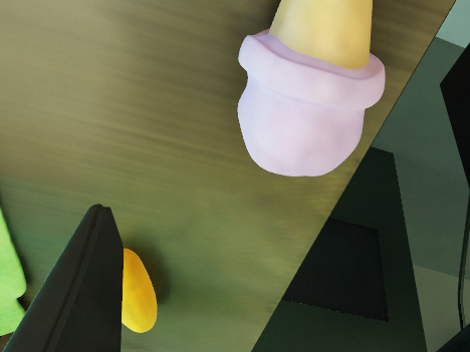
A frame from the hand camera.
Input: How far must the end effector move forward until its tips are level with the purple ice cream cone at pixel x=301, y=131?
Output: 5.2 centimetres
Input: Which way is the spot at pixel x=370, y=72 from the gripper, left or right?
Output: Right
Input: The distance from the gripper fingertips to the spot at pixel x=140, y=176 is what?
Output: 13.8 centimetres
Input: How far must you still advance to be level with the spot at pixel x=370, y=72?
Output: 6.5 centimetres
